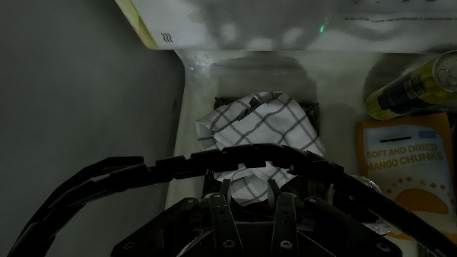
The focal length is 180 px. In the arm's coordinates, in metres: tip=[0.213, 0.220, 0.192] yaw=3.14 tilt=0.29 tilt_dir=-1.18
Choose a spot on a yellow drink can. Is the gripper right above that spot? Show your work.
Yellow drink can: at (451, 68)
Spot straight below the gripper: (254, 177)
Error right in the picture ≈ 0.236 m
Error up in the picture ≈ 0.133 m
Picture right, in the arm's axes = (cos(yaw), sin(yaw)) = (cos(3.14), sin(3.14)) = (-1.000, 0.002)
Picture up, in the arm's axes = (-sin(yaw), cos(yaw)) = (-0.002, -1.000)
Move = error right · picture right + error up · picture up = 0.236 · (-1.000, 0.002) + 0.133 · (-0.002, -1.000) = (-0.236, -0.133) m
Target = tip + move = (0.213, 0.220) + (-0.236, -0.133) = (-0.023, 0.087) m
Distance to move = √((-0.236)² + (-0.133)²) = 0.271 m
Lined up (within 0.02 m)? 0.271 ≥ 0.02, so no
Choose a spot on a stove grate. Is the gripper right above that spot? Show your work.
Stove grate: at (309, 110)
Spot straight below the gripper: (254, 177)
Error right in the picture ≈ 0.101 m
Error up in the picture ≈ 0.117 m
Picture right, in the arm's axes = (cos(yaw), sin(yaw)) = (cos(3.14), sin(3.14)) = (-1.000, 0.002)
Picture up, in the arm's axes = (-sin(yaw), cos(yaw)) = (-0.002, -1.000)
Move = error right · picture right + error up · picture up = 0.101 · (-1.000, 0.002) + 0.117 · (-0.002, -1.000) = (-0.101, -0.117) m
Target = tip + move = (0.213, 0.220) + (-0.101, -0.117) = (0.112, 0.103) m
Distance to move = √((-0.101)² + (-0.117)²) = 0.155 m
Lined up (within 0.02 m)? 0.155 ≥ 0.02, so no
